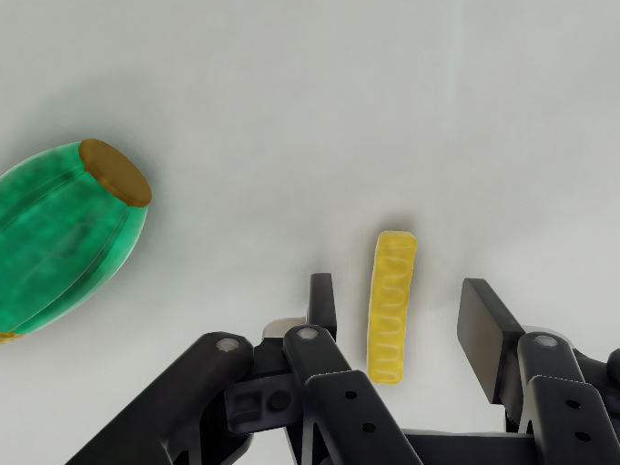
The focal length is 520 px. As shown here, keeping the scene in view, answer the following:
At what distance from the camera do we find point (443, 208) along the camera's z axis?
17.3 centimetres

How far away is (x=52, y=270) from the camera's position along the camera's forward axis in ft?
0.448

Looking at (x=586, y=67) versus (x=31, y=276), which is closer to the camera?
(x=31, y=276)

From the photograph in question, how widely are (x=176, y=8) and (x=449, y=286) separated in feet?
0.413

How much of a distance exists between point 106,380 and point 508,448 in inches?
5.87

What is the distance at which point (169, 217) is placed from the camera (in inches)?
6.86

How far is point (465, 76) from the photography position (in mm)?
161

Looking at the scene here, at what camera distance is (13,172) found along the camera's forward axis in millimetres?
139

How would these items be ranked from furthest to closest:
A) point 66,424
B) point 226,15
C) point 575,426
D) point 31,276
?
point 66,424 > point 226,15 > point 31,276 > point 575,426

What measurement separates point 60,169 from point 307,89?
2.97 inches

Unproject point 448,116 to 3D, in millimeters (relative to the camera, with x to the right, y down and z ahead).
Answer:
(44, -37, 165)

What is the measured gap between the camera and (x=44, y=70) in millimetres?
161

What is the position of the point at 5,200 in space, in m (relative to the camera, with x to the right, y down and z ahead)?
(-0.079, -0.008, 0.134)

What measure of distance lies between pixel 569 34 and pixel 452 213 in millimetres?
64

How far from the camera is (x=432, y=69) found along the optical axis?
16.1cm

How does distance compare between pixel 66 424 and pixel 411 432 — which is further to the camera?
pixel 66 424

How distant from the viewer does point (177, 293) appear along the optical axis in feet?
0.597
